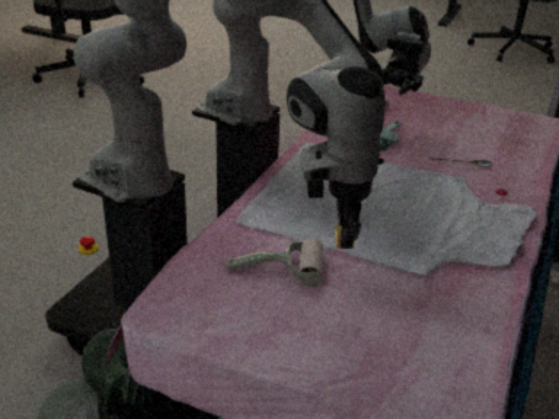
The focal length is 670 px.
If I'm looking through this camera, how far away is the lint roller at pixel (309, 280) in m?
=> Approx. 1.31 metres.
If you measured from the camera, would the point at (224, 109) or the paper roll at pixel (309, 248) be closer?
=> The paper roll at pixel (309, 248).
distance camera the point at (131, 233)
Answer in m.
=> Approx. 1.62 metres.
Along the viewing direction, how far away is the point at (118, 134) in m?
=> Approx. 1.51 metres.
What's the range from the camera to the point at (238, 112) in m?
=> Approx. 1.94 metres.
How far is the point at (258, 99) from me, looking through this camera in m?
=> Approx. 1.93 metres.
How far into the scene is the point at (124, 121), counting from the camera in m?
=> Approx. 1.48 metres.
